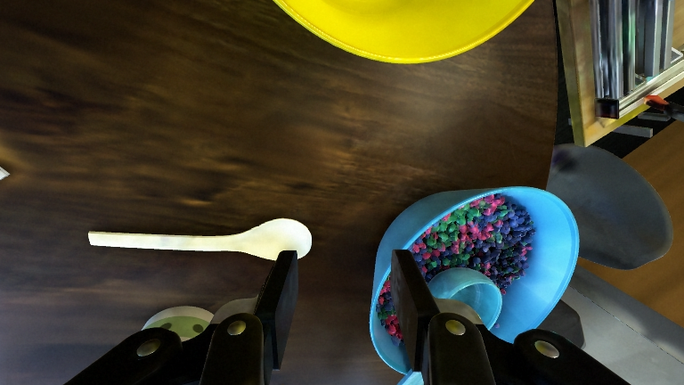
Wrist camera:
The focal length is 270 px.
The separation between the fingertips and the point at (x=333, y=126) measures 11.1 cm.
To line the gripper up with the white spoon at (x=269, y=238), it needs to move 5.7 cm to the left.
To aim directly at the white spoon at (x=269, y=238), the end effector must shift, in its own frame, down.
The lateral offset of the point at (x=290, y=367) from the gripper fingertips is 5.3 cm to the left.
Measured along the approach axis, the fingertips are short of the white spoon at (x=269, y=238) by 9.0 cm.
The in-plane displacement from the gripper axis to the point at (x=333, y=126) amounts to 0.7 cm to the left and 5.2 cm up.
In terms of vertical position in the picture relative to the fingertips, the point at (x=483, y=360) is further down.
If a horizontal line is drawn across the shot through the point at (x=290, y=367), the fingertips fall above it.
